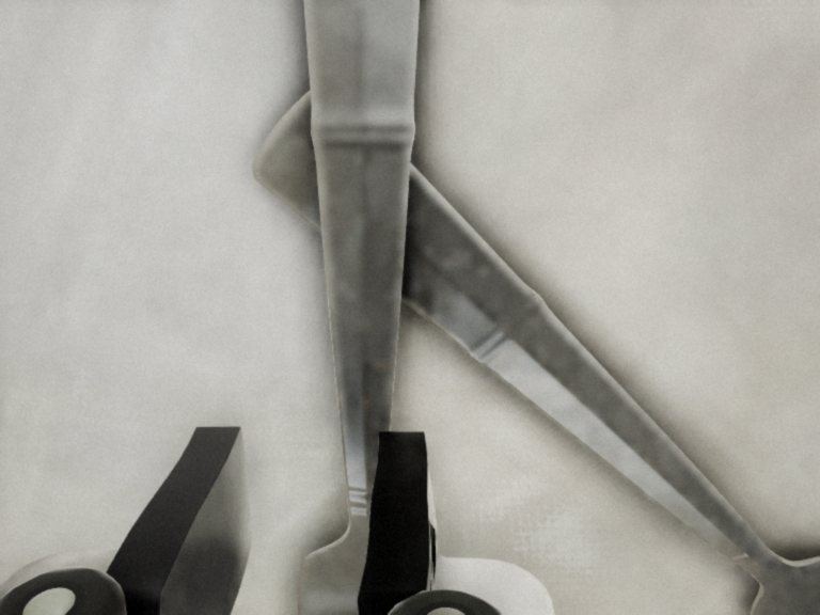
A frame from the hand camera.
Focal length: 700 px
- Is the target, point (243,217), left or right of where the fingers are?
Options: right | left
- left
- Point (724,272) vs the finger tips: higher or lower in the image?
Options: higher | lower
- higher
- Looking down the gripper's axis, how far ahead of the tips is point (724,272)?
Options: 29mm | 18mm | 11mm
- 29mm
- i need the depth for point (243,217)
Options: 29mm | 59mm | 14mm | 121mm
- 121mm
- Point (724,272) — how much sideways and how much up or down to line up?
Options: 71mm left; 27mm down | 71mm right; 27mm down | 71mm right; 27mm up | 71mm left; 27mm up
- 71mm right; 27mm up
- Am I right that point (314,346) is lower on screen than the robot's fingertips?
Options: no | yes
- no
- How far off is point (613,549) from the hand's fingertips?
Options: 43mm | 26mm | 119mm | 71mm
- 71mm
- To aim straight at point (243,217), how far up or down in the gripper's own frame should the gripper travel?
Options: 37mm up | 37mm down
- 37mm up
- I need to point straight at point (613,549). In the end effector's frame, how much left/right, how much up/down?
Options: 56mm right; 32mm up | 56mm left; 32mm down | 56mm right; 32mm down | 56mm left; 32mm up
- 56mm right; 32mm down
